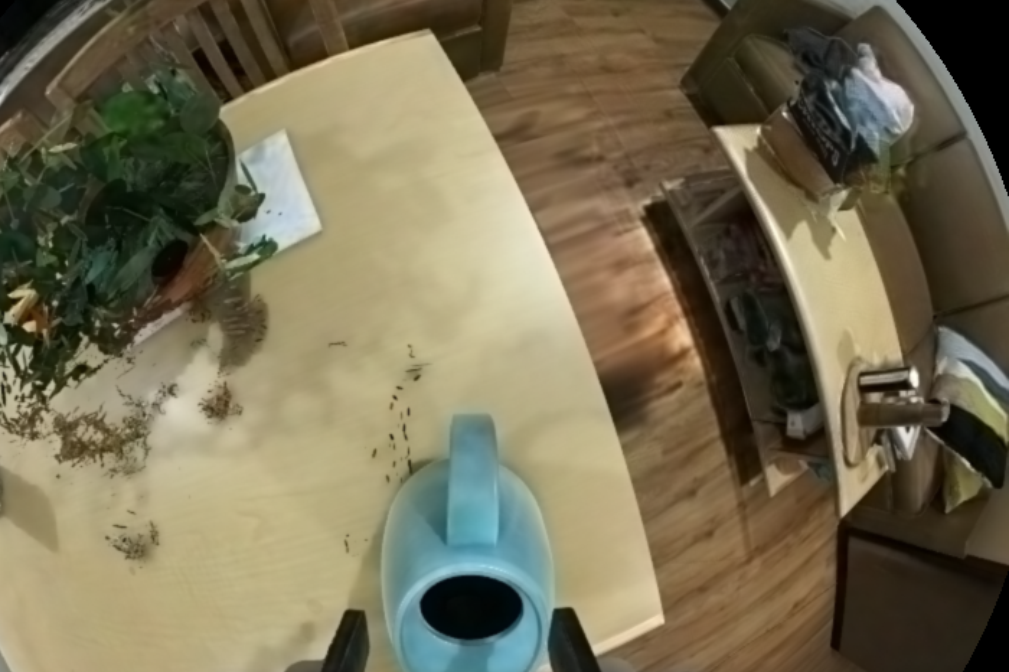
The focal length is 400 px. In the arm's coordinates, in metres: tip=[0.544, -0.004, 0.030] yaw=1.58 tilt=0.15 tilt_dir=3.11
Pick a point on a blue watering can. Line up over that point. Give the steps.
Blue watering can: pixel (436, 560)
Going straight down, the gripper lands at: (457, 572)
Gap right in the picture ≈ -0.011 m
Gap up in the picture ≈ 0.003 m
Picture right, in the arm's axes = (cos(yaw), sin(yaw)) = (cos(1.58), sin(1.58)) = (-0.009, 1.000)
Picture up, in the arm's axes = (-sin(yaw), cos(yaw)) = (-1.000, -0.009)
Move = gap right × picture right + gap up × picture up = -0.011 × (-0.009, 1.000) + 0.003 × (-1.000, -0.009) = (-0.003, -0.011) m
Goal = tip + move = (0.544, -0.004) + (-0.003, -0.011) = (0.541, -0.015) m
Distance to move = √((-0.003)² + (-0.011)²) = 0.011 m
Lined up to begin with (within 0.02 m)? 0.011 < 0.02, so yes
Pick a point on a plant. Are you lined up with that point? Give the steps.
Plant: pixel (163, 208)
Going straight down, the gripper lands at: (457, 572)
Gap right in the picture ≈ -0.224 m
Gap up in the picture ≈ 0.226 m
Picture right, in the arm's axes = (cos(yaw), sin(yaw)) = (cos(1.58), sin(1.58)) = (-0.009, 1.000)
Picture up, in the arm's axes = (-sin(yaw), cos(yaw)) = (-1.000, -0.009)
Move = gap right × picture right + gap up × picture up = -0.224 × (-0.009, 1.000) + 0.226 × (-1.000, -0.009) = (-0.224, -0.226) m
Goal = tip + move = (0.544, -0.004) + (-0.224, -0.226) = (0.320, -0.230) m
Distance to move = √((-0.224)² + (-0.226)²) = 0.318 m
Lined up (within 0.02 m)? 0.318 ≥ 0.02, so no
